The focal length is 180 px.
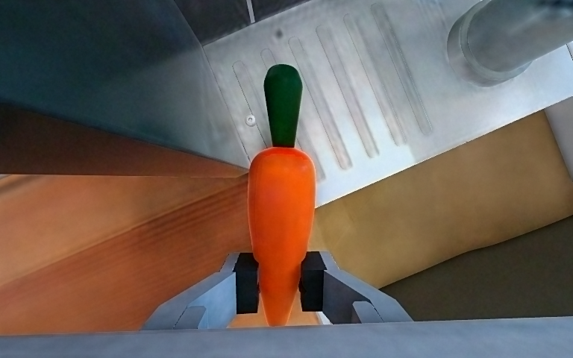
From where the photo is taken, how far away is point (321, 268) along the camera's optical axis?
0.069 metres

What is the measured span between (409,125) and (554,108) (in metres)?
0.242

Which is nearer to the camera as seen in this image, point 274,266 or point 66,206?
point 274,266

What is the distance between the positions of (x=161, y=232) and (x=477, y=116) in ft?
0.677

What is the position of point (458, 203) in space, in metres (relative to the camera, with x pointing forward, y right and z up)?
(0.211, 0.208, -0.029)

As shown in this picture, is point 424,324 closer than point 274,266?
Yes

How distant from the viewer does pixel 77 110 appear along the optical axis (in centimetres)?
1.4

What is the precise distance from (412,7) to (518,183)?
0.243 metres

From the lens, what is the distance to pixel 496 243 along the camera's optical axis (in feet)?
0.683

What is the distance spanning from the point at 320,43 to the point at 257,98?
51 millimetres

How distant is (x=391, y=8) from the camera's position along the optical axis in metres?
0.107

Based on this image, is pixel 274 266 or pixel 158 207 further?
pixel 158 207

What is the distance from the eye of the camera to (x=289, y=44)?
10.5cm

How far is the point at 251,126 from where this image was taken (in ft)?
0.343

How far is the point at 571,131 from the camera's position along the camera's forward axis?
190mm

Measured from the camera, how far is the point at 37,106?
0.012 m

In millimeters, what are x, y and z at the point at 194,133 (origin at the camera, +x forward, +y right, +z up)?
(38, -20, 10)
